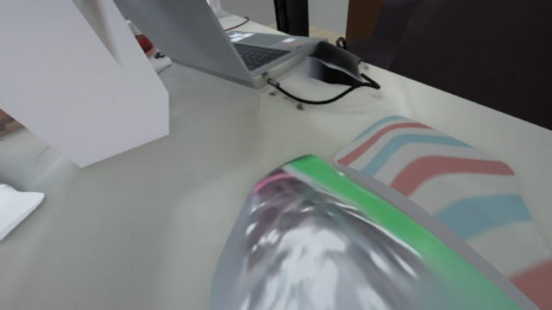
Measured in 3D, the distance from point 293,259 to the black cable near 363,76 is 27.4 centimetres.
The camera is separated from point 284,55 by 34.3 centimetres.
From the viewpoint of this photo, the black cable near 363,76 is 27.5 centimetres away.
The z-distance from the camera to point 333,306 is 7.0 centimetres.
Looking through the camera, point 518,21 is about 42.6 centimetres away.
The estimated distance from point 518,21 to point 378,232 is 67.7 centimetres.
